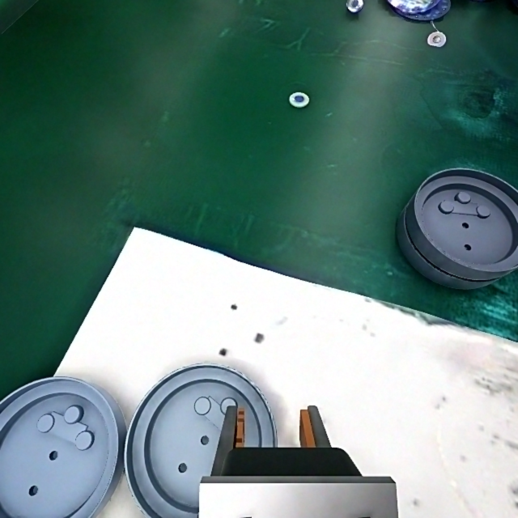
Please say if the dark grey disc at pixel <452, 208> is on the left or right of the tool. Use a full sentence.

In the photo, the dark grey disc at pixel <452, 208> is found to the right of the gripper.

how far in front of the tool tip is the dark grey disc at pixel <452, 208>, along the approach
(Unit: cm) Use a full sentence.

Depth-wise, along the approach, the dark grey disc at pixel <452, 208> lies in front of the fingers by 6.8cm.

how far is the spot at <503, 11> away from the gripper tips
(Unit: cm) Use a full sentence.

The distance separating the spot at <503, 11> from the fingertips is 39.7cm.

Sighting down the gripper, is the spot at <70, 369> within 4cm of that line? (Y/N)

N

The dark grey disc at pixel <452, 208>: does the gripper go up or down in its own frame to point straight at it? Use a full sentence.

For pointing at the dark grey disc at pixel <452, 208>, the required vertical shift in gripper coordinates is up.

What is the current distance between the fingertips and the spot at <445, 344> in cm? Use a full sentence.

The Euclidean distance from the gripper fingertips to the spot at <445, 344> is 10.0cm.

